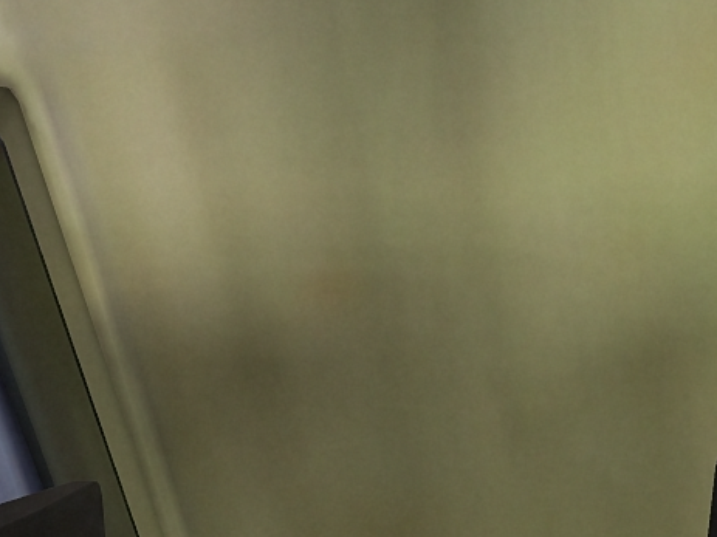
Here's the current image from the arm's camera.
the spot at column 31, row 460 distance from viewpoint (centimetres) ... 12.8
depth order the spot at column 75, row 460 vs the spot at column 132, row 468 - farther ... spot at column 132, row 468
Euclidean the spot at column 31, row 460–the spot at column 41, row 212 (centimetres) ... 3.6
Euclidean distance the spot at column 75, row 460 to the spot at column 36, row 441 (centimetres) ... 1.0
